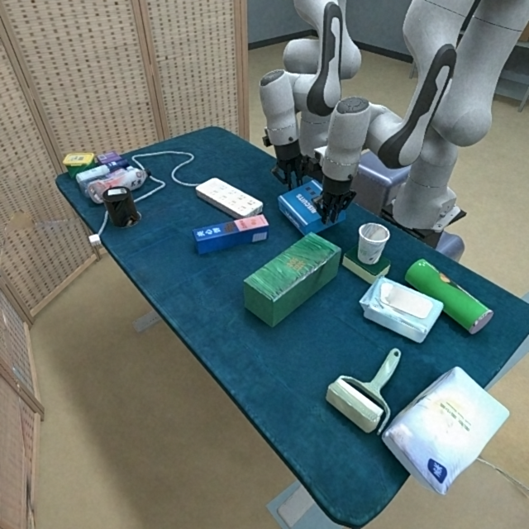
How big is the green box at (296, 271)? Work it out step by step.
Real size ~ 26.5 cm
Endpoints: (250, 310), (331, 243)
Size in pixels = sqrt((331 - 250)**2 + (310 - 243)**2) = 105 px
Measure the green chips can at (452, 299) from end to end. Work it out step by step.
Real size ~ 19.0 cm
Endpoints: (411, 266), (477, 318)
Size in pixels = sqrt((477 - 411)**2 + (318 - 266)**2) = 84 px
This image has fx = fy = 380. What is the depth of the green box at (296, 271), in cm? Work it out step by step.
Depth = focal length * real size / size in pixels = 380 * 26.5 / 105 = 95.9 cm
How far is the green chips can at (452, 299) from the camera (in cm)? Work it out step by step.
Depth = focal length * real size / size in pixels = 380 * 19.0 / 84 = 86.0 cm
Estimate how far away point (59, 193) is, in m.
1.764
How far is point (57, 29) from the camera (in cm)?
144.5
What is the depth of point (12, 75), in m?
1.422
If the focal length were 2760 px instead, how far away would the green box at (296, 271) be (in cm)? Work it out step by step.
Depth = focal length * real size / size in pixels = 2760 * 26.5 / 105 = 696.6 cm
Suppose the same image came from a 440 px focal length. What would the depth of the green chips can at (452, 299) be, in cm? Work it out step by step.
Depth = focal length * real size / size in pixels = 440 * 19.0 / 84 = 99.5 cm
